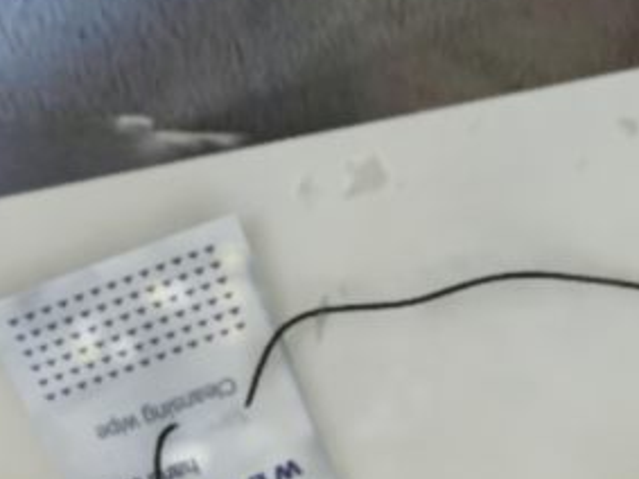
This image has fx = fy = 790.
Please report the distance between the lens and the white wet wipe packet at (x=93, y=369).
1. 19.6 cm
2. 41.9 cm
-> 1
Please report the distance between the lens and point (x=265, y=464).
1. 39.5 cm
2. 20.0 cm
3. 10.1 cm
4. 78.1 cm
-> 2
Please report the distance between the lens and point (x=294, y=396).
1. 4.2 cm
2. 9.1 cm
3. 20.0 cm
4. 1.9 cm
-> 3
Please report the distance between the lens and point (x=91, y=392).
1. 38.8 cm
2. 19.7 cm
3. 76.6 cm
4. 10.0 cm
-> 2
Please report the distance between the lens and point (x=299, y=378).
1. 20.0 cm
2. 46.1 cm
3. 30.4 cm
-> 1
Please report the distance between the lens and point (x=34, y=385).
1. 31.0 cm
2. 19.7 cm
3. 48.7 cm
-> 2
